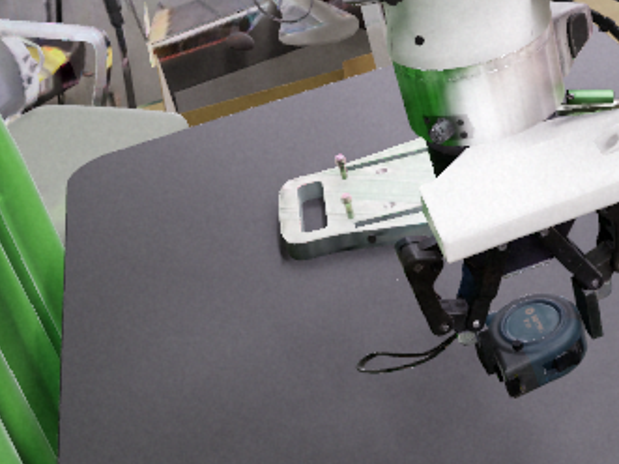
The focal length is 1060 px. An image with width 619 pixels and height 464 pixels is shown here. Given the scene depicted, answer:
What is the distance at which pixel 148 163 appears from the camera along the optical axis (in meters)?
1.307

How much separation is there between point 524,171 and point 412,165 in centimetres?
59.1

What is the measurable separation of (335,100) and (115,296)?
0.407 meters

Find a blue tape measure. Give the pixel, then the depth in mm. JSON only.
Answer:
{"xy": [526, 348], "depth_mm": 646}

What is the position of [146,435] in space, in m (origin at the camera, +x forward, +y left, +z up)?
(0.891, 0.135, -0.168)

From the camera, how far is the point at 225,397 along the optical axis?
2.970 ft

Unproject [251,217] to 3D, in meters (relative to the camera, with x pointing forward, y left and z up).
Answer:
(1.139, 0.062, 0.015)

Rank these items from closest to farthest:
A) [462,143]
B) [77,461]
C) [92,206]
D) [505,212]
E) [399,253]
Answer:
[505,212], [462,143], [399,253], [77,461], [92,206]

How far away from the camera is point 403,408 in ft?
2.755

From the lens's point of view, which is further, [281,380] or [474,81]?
[281,380]

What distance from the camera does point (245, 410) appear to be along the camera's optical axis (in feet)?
2.903

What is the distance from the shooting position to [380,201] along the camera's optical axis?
106.1 centimetres

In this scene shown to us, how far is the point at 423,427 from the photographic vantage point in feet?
2.681

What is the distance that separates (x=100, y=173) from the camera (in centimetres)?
131.9

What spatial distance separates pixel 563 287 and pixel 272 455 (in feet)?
0.949

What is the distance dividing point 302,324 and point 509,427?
23.7 centimetres

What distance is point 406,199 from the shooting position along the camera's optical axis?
105.2 cm

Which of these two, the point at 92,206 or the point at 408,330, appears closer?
the point at 408,330
